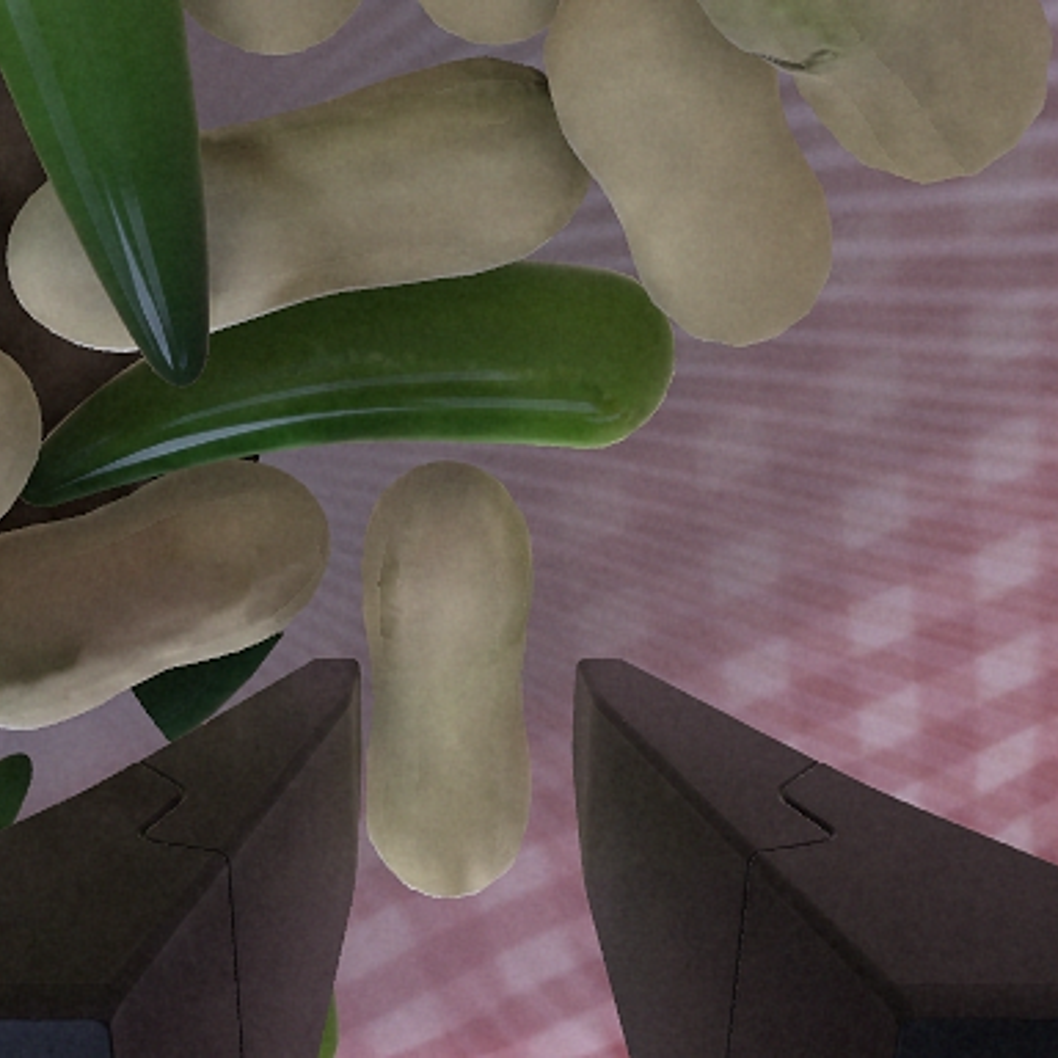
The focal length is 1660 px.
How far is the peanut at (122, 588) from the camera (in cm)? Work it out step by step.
Actual span ~ 1.4 cm
Opposite edges: (94, 509), (153, 674)
Span in the image = sqrt((153 - 94)**2 + (674 - 509)**2) = 175 px
Distance from the camera = focal length * actual span / span in the image = 1660 * 1.4 / 175 = 13.3 cm
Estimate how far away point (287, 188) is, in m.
0.115
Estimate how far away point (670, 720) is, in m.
0.119
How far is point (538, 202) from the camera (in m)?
0.117
